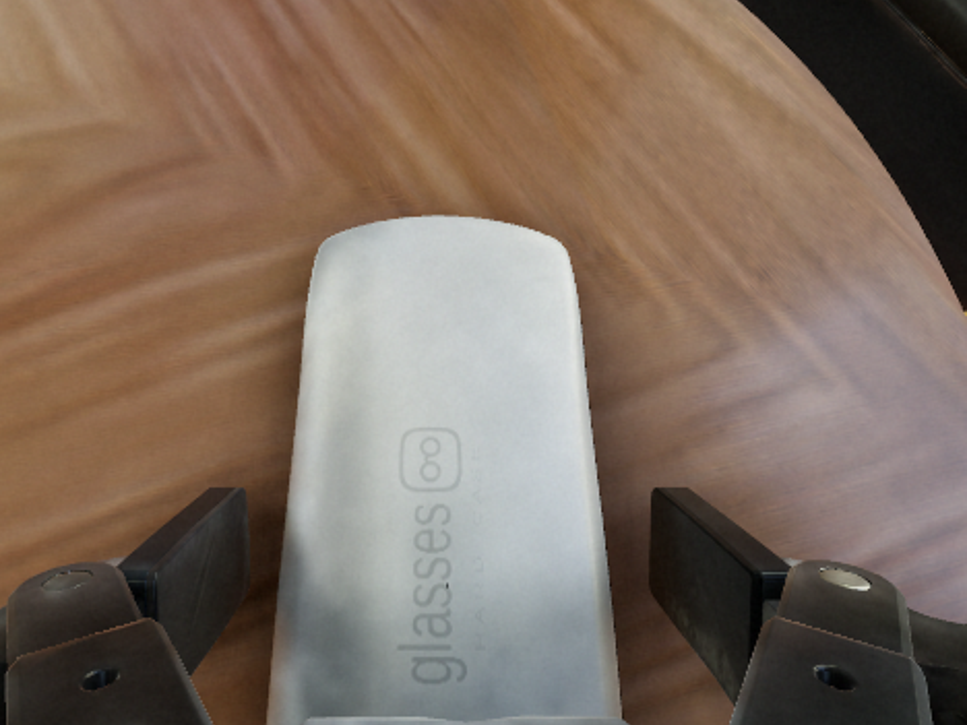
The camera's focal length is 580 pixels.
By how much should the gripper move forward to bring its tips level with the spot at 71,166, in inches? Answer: 1.8 in.
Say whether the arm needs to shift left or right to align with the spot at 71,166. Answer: Left.
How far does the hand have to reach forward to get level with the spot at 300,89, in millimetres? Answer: About 60 mm, forward only.
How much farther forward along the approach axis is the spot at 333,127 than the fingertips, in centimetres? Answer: 5.4 cm ahead.
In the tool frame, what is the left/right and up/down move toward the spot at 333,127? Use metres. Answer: Shift 0.033 m left and 0.099 m up.
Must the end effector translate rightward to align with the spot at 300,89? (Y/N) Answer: N.
